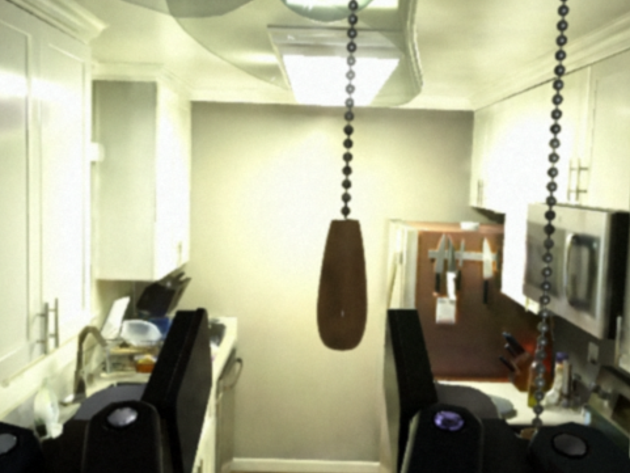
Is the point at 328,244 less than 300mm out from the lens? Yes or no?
Yes
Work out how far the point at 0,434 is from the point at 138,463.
25mm
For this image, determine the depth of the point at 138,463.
100mm
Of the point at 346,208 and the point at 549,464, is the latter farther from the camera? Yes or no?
No
